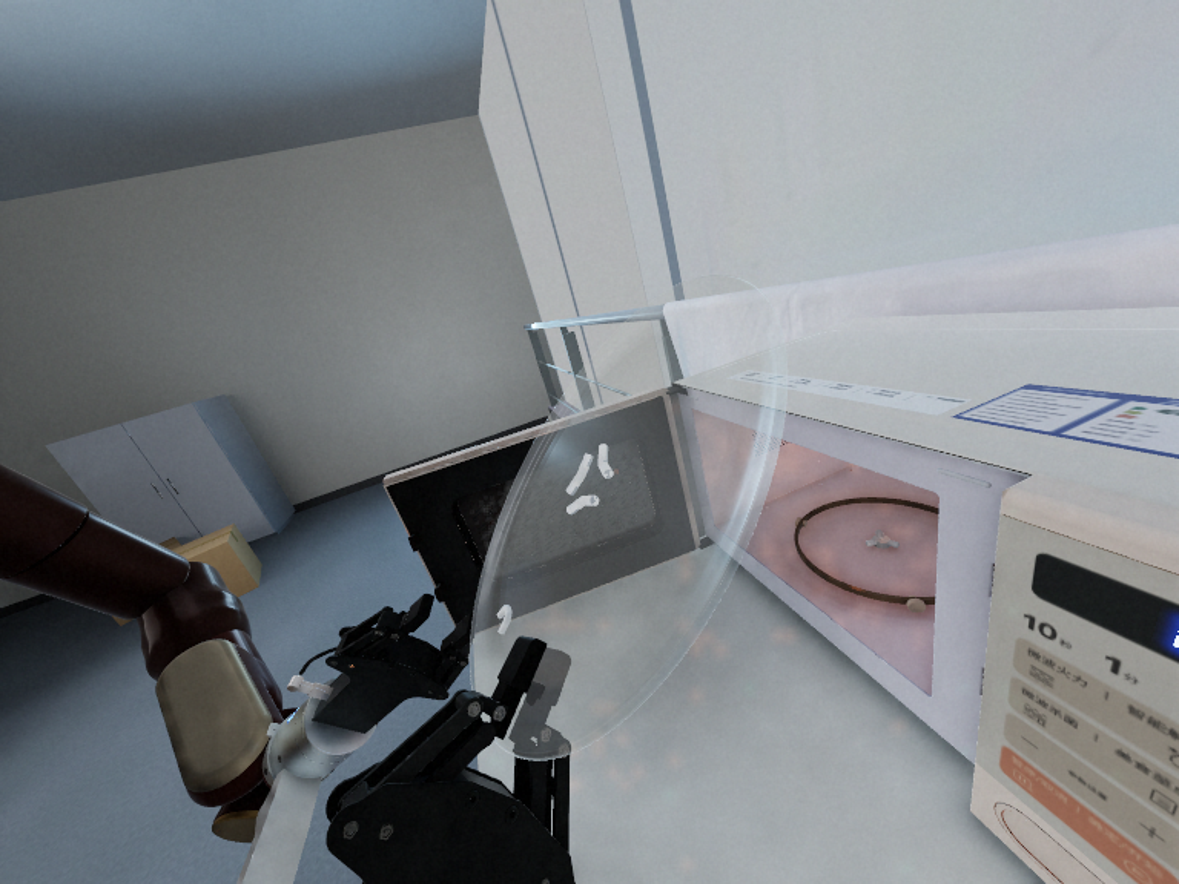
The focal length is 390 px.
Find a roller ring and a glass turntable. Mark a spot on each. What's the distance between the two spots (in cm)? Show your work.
Roller ring: at (917, 603), depth ≈ 36.6 cm
Glass turntable: at (699, 359), depth ≈ 17.7 cm
Offset across the image ≈ 31.6 cm
Depth offset = 36.6 - 17.7 = 18.9 cm
Distance = √(offset across the image² + depth offset²) = √(31.6² + 18.9²) = 36.8 cm
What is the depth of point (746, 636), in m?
0.44
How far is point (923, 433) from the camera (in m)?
0.24
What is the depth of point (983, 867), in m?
0.25
